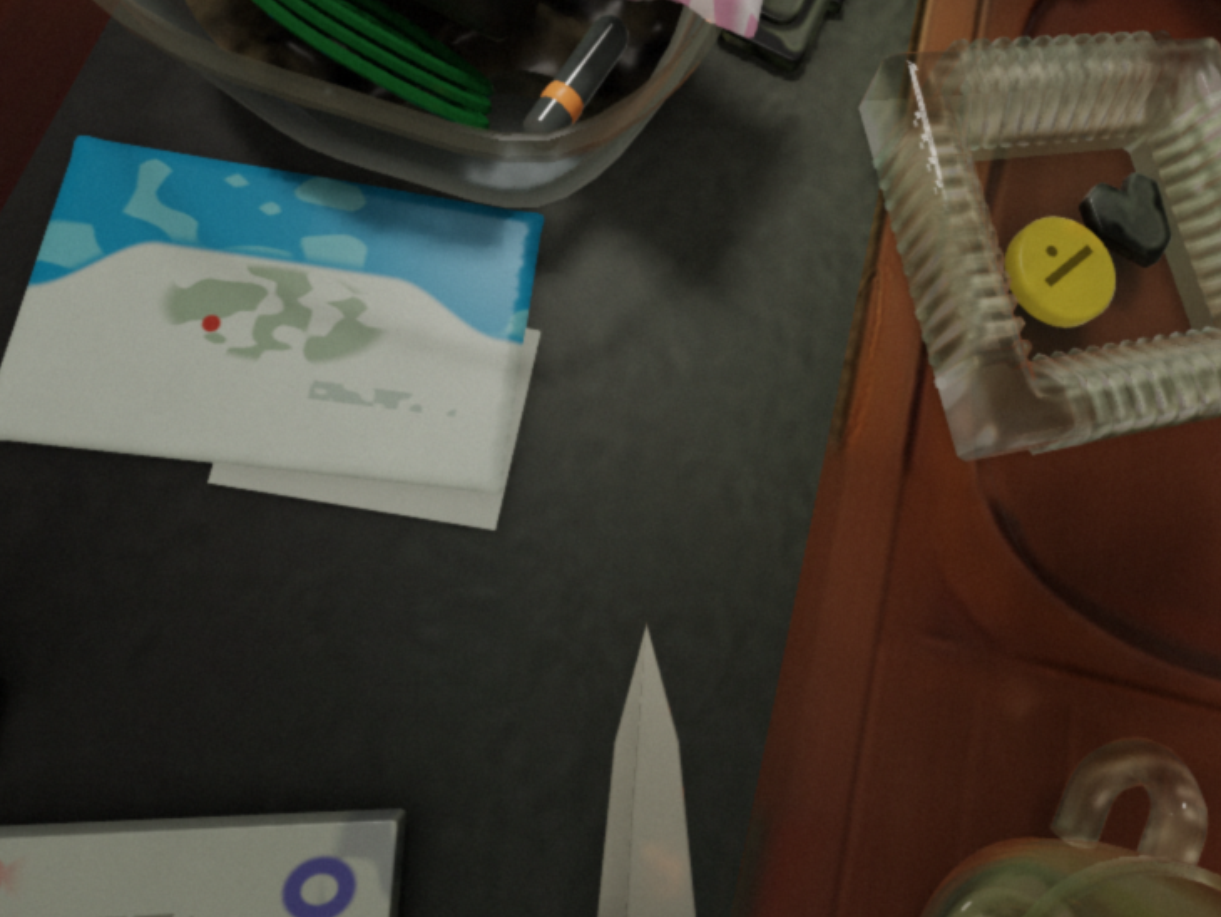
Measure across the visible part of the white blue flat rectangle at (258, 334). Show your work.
Real size: about 10.9 cm
Edge pixels: (239, 465), (284, 170)
Size in the image = sqrt((284 - 239)^2 + (465 - 170)^2) = 298 px
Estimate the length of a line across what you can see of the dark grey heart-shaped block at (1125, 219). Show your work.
Real size: about 3.5 cm
Edge pixels: (1116, 187), (1139, 266)
Size in the image = sqrt((1139 - 1116)^2 + (266 - 187)^2) = 82 px
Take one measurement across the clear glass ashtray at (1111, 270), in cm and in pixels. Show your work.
Real size: about 16.8 cm
Edge pixels: (1053, 38), (1152, 431)
Size in the image = sqrt((1152 - 1053)^2 + (431 - 38)^2) = 405 px
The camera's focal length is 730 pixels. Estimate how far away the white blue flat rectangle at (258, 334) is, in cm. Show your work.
Distance = focal length * real size / size in the image = 730 * 10.9 / 298 = 26.7 cm
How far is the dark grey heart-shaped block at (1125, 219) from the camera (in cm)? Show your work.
Distance = focal length * real size / size in the image = 730 * 3.5 / 82 = 31.2 cm
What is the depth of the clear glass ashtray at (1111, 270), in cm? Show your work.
Distance = focal length * real size / size in the image = 730 * 16.8 / 405 = 30.3 cm
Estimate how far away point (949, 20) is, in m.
0.346
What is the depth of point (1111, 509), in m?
0.307
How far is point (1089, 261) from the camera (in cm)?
30.1
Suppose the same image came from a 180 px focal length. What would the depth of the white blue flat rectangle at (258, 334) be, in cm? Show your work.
Distance = focal length * real size / size in the image = 180 * 10.9 / 298 = 6.6 cm
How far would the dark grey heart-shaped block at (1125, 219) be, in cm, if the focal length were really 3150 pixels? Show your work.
Distance = focal length * real size / size in the image = 3150 * 3.5 / 82 = 134.5 cm
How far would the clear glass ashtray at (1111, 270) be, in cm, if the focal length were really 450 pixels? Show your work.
Distance = focal length * real size / size in the image = 450 * 16.8 / 405 = 18.7 cm
